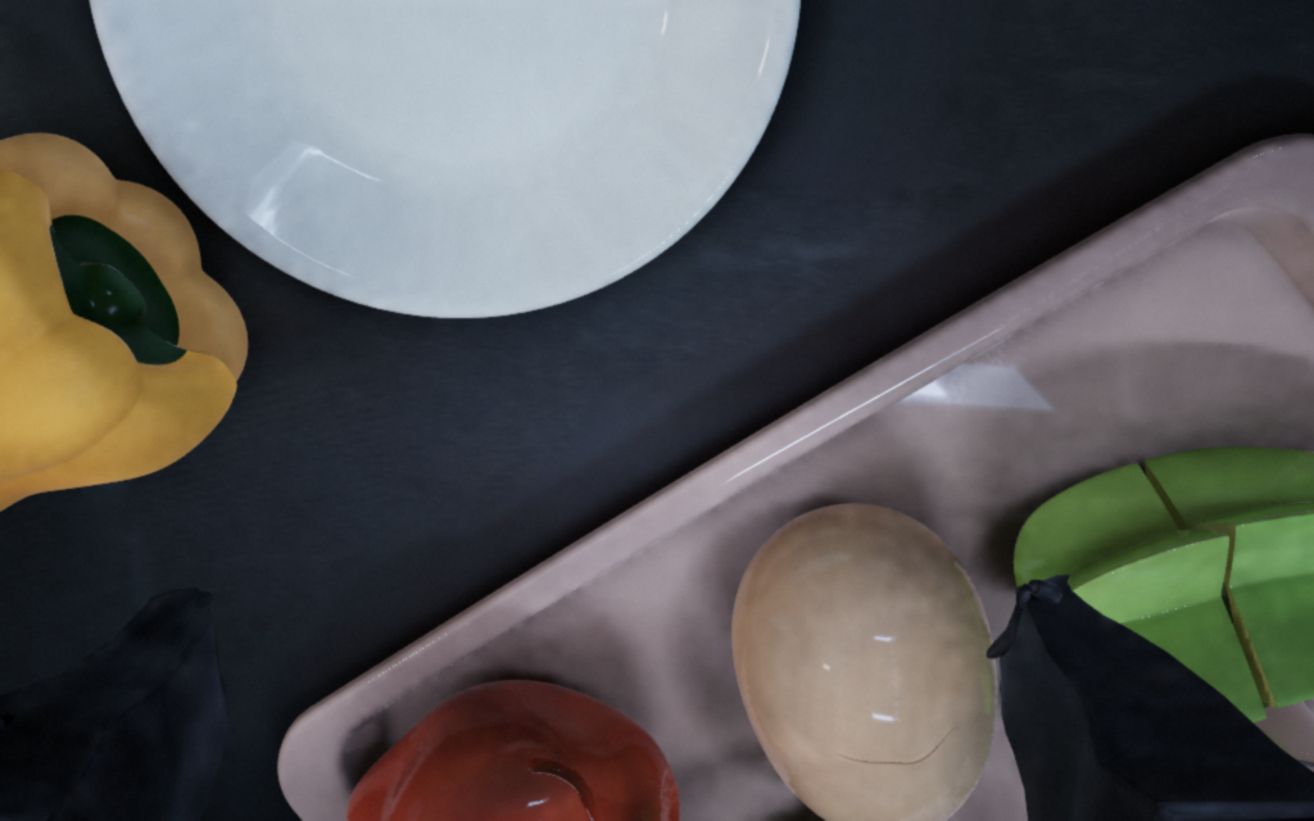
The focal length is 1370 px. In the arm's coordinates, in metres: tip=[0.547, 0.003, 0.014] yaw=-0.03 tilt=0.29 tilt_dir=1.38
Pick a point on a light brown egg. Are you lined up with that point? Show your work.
Light brown egg: at (836, 713)
Going straight down, the gripper lands at: (596, 188)
Error right in the image ≈ 0.035 m
Error up in the image ≈ -0.072 m
Image right, in the arm's axes = (cos(yaw), sin(yaw)) = (cos(-0.03), sin(-0.03)) = (1.000, -0.030)
Image up, in the arm's axes = (-sin(yaw), cos(yaw)) = (0.030, 1.000)
Move = error right × image right + error up × image up = 0.035 × (1.000, -0.030) + (-0.072) × (0.030, 1.000) = (0.033, -0.073) m
Goal = tip + move = (0.547, 0.003) + (0.033, -0.073) = (0.580, -0.070) m
Length of the move = √(0.033² + (-0.073)²) = 0.080 m
Lined up (within 0.02 m)? 0.080 ≥ 0.02, so no
